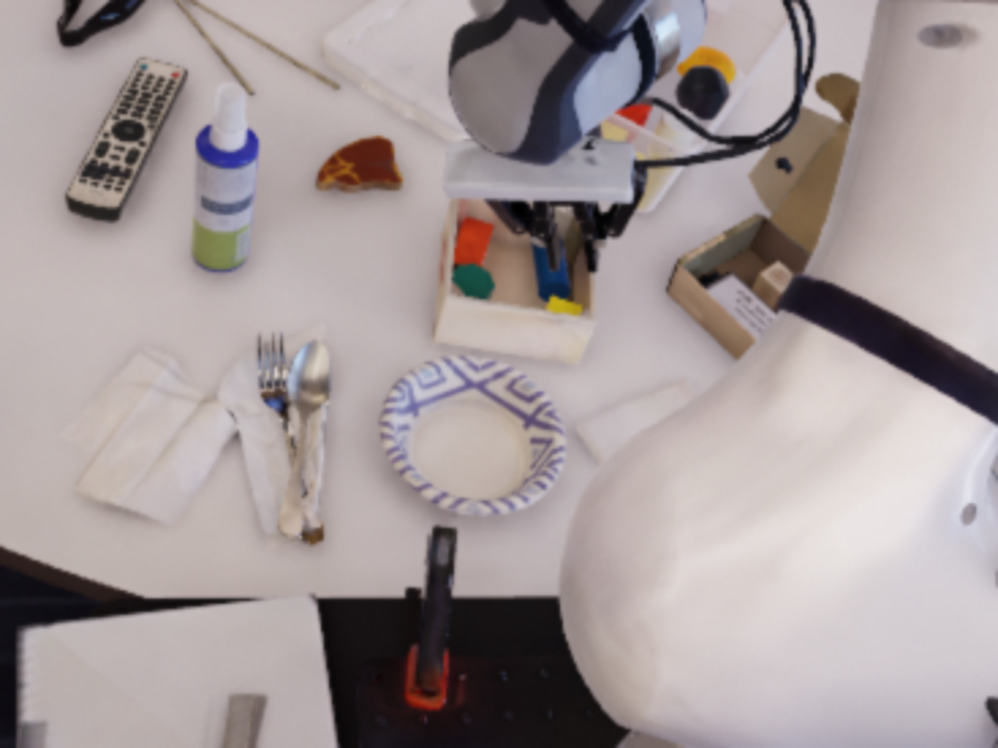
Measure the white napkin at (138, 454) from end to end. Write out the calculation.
Physical size ≈ 12.3 cm
Endpoints: (94, 500), (199, 392)
Apparent size = sqrt((199 - 94)^2 + (500 - 392)^2) = 151 px
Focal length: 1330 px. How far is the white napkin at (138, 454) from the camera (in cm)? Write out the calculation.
Depth = focal length * physical size / apparent size = 1330 * 12.3 / 151 = 108.3 cm
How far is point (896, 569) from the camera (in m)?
0.385
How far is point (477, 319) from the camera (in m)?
1.135
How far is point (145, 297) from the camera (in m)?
1.126
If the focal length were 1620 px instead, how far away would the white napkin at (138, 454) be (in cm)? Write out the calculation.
Depth = focal length * physical size / apparent size = 1620 * 12.3 / 151 = 132.0 cm
